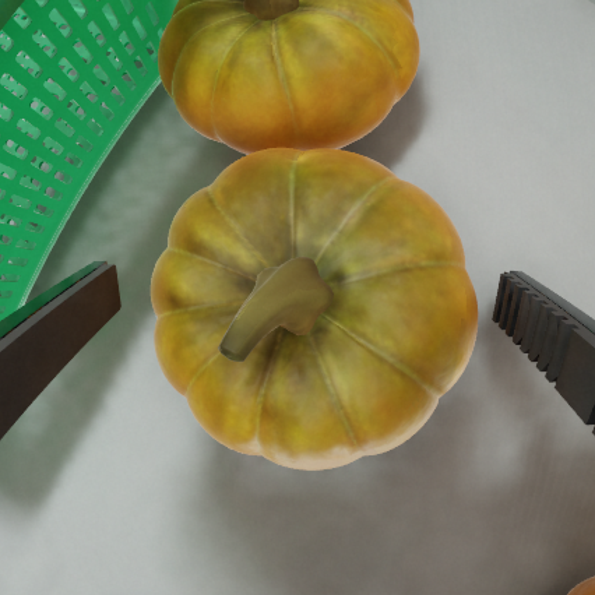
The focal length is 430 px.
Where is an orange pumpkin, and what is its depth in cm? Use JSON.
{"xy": [344, 358], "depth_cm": 8.0}
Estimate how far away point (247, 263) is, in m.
0.086
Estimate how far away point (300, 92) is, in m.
0.091
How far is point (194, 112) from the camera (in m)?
0.102
